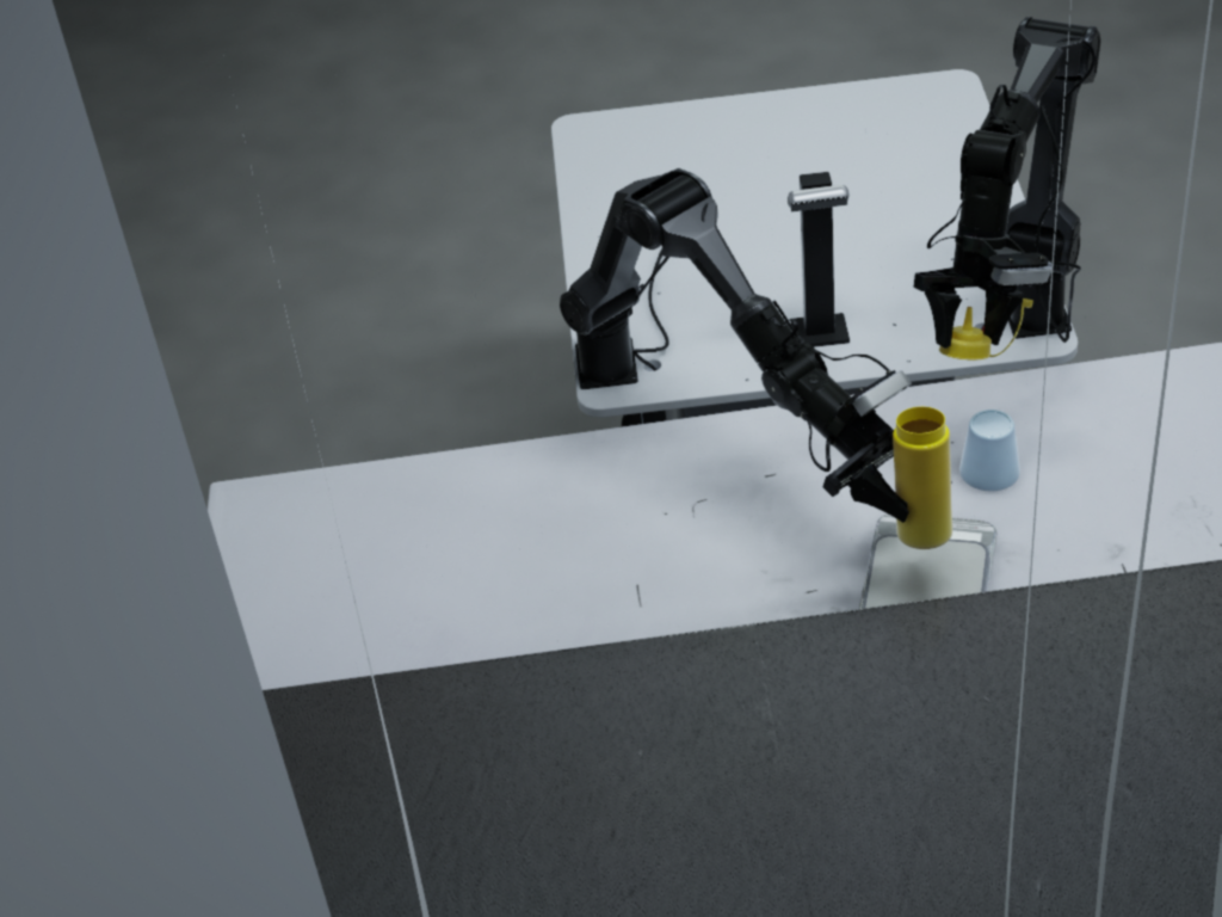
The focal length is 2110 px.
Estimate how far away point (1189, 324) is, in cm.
400.0
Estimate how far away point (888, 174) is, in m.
3.175
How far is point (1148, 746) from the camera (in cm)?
221.9
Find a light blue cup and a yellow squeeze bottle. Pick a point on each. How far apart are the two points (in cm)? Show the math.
Light blue cup: at (989, 431), depth: about 261.8 cm
Yellow squeeze bottle: at (932, 497), depth: about 238.7 cm
Gap across the image: about 13.1 cm
Depth gap = 261.8 - 238.7 = 23.1 cm
Total distance = sqrt(gap across the image^2 + depth gap^2) = sqrt(13.1^2 + 23.1^2) = 26.6 cm
